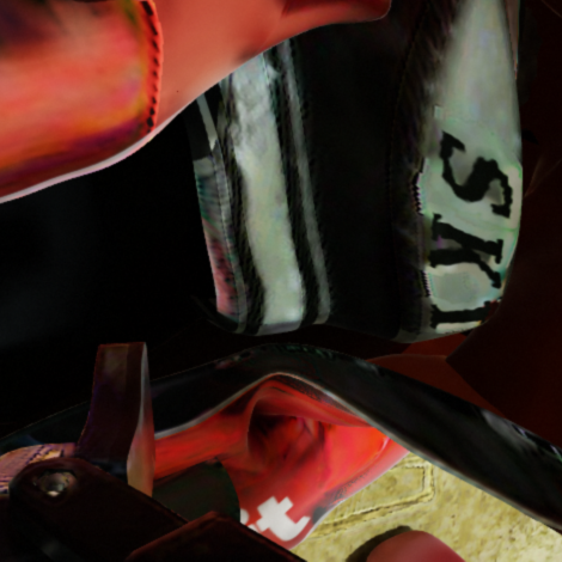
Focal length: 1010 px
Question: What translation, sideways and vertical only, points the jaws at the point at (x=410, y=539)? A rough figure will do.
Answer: Shift 2 inches to the right and 8 inches down.

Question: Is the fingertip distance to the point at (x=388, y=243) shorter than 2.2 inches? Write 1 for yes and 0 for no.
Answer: 0

